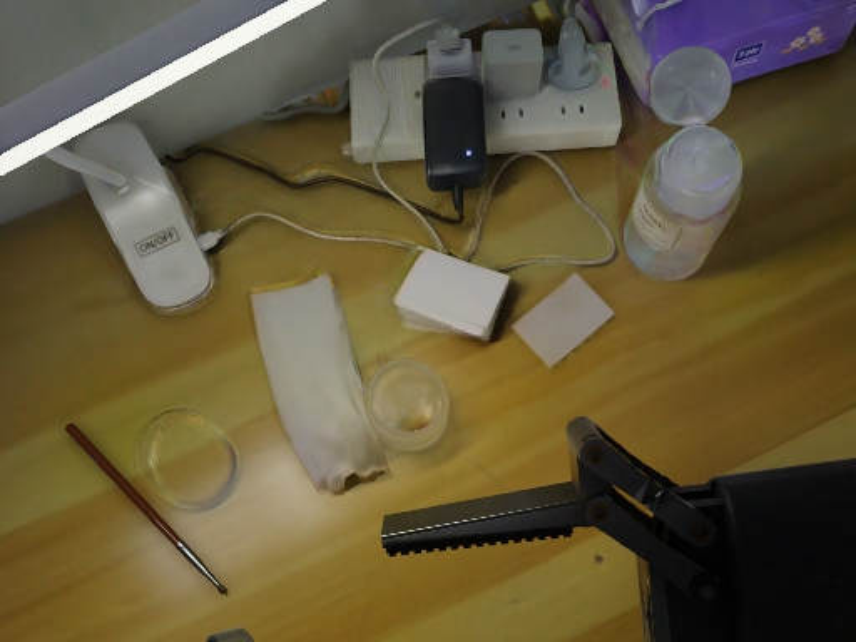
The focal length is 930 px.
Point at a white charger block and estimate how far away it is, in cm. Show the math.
Position in the image: (510, 54)
Edge pixels: (512, 30), (512, 96)
Apparent size = 96 - 30 = 66 px
Physical size ≈ 4.6 cm
Distance from the camera = focal length · physical size / apparent size = 930 · 4.6 / 66 = 64.8 cm
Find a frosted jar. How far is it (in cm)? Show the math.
Position in the image: (408, 423)
Edge pixels: (407, 357), (407, 450)
Apparent size = 450 - 357 = 93 px
Physical size ≈ 5.9 cm
Distance from the camera = focal length · physical size / apparent size = 930 · 5.9 / 93 = 59.0 cm
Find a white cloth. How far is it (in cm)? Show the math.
Position in the image: (308, 383)
Edge pixels: (274, 398), (359, 373)
Apparent size = √((359 - 274)² + (398 - 373)²) = 89 px
Physical size ≈ 5.7 cm
Distance from the camera = focal length · physical size / apparent size = 930 · 5.7 / 89 = 59.6 cm
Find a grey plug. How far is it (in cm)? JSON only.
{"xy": [575, 50], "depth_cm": 63.0}
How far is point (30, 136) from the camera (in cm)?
30.1
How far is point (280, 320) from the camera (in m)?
0.62
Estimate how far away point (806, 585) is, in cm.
30.2
